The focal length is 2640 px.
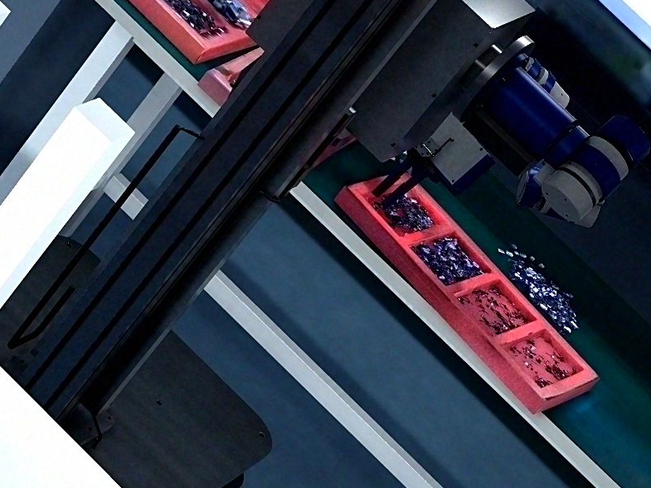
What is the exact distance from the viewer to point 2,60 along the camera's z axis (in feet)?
15.040

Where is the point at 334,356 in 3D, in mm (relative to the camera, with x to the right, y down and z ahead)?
(19, 232, 5419)

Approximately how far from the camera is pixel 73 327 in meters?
3.842

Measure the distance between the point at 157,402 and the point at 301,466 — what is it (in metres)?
0.900

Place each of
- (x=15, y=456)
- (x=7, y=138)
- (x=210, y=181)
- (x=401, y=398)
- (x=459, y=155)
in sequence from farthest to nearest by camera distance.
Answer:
(x=401, y=398), (x=7, y=138), (x=459, y=155), (x=210, y=181), (x=15, y=456)

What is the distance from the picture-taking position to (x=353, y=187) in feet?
14.078

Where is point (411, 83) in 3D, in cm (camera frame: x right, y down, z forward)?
(12.2, -22.8, 374.1)

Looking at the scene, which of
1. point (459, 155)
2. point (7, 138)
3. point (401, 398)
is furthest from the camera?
point (401, 398)

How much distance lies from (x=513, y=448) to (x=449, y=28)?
6.730 feet

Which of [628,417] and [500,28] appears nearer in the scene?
[500,28]

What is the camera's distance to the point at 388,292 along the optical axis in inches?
227.25

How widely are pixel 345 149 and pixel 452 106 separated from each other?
1.936 ft

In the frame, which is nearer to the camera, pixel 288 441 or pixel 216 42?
pixel 216 42

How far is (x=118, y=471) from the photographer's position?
12.984 ft

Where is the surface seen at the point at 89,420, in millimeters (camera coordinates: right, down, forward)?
(-356, 267, 3983)

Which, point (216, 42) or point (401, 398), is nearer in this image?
point (216, 42)

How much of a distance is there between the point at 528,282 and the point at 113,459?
889 mm

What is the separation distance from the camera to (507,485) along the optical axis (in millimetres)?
5468

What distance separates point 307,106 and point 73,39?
1.207 metres

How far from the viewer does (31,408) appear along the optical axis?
2.425 meters

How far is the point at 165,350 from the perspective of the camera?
429.2cm

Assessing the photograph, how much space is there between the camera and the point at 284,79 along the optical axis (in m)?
3.600

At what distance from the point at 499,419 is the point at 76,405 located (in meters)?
1.878
